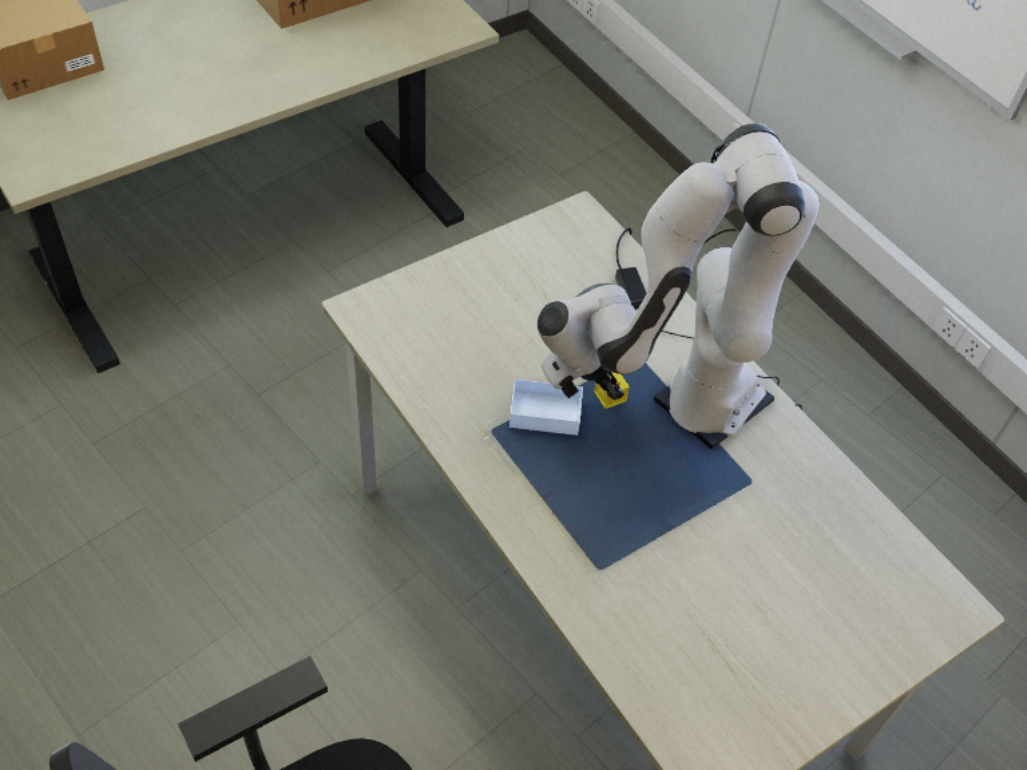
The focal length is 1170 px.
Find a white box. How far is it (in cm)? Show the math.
Pixel: (542, 408)
Edges: (512, 403), (580, 411)
Span in the image = √((580 - 512)² + (411 - 403)²) = 68 px
Actual span ≈ 14.7 cm
Distance = focal length · actual span / span in the image = 1170 · 14.7 / 68 = 252.9 cm
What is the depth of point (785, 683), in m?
2.153
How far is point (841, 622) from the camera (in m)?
2.238
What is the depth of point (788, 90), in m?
3.478
